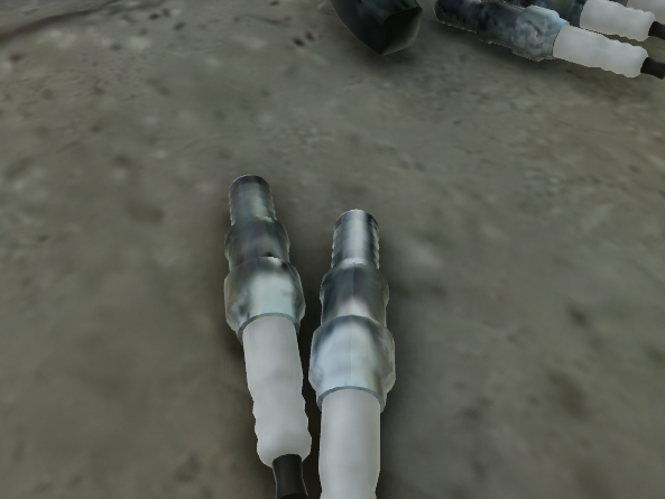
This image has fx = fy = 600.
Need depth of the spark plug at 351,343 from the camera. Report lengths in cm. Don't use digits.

Twelve centimetres

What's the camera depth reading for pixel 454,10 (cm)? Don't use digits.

Twenty-one centimetres

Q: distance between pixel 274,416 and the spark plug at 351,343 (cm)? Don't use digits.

Two centimetres

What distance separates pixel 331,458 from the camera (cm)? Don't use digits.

Ten centimetres

